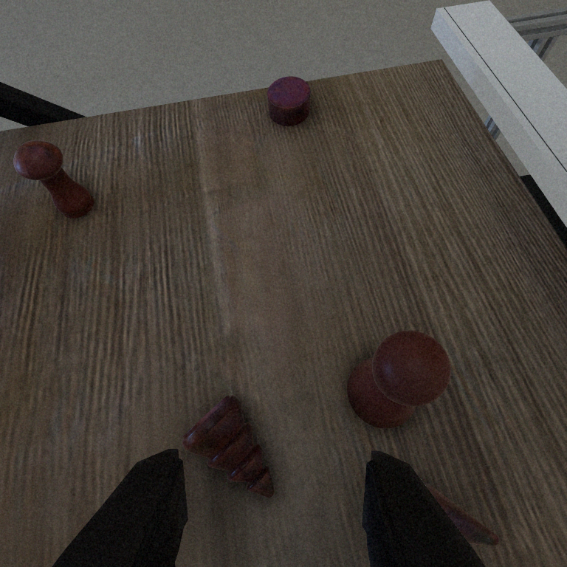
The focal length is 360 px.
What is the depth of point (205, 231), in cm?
25.8
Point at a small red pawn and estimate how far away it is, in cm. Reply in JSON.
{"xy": [29, 165], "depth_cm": 22.1}
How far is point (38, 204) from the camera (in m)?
0.275
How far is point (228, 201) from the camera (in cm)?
26.9
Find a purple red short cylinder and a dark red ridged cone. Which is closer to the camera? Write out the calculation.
Purple red short cylinder: pixel (286, 106), depth ~ 28.7 cm
Dark red ridged cone: pixel (224, 444), depth ~ 17.0 cm
Comparison: 17.0 < 28.7
Closer: dark red ridged cone
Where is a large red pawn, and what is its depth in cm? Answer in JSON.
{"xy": [408, 384], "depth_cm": 13.8}
